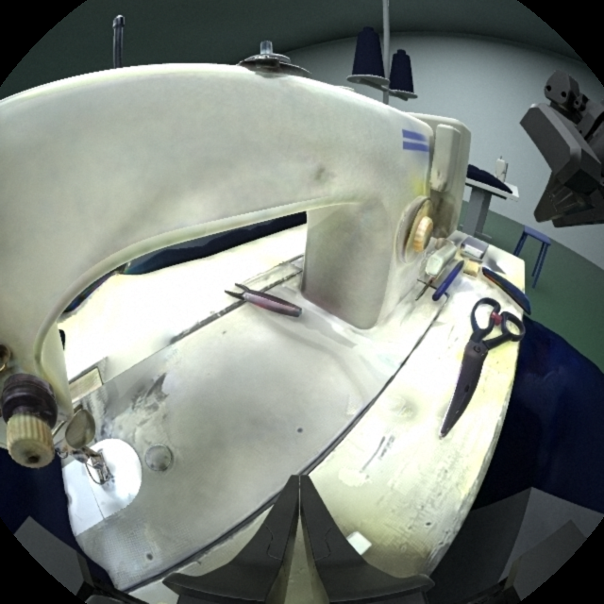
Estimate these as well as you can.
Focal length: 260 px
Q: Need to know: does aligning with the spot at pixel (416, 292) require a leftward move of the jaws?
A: no
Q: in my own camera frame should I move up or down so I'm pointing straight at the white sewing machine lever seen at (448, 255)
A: up
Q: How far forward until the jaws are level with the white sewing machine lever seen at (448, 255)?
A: roughly 15.3 centimetres
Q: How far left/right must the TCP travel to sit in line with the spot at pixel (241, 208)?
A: left: 2.3 centimetres
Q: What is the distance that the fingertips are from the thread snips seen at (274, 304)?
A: roughly 19.4 centimetres
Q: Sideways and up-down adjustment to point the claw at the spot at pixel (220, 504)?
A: left: 5.3 centimetres and down: 5.1 centimetres
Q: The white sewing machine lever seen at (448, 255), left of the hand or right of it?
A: right
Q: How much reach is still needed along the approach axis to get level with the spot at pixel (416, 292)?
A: roughly 22.5 centimetres
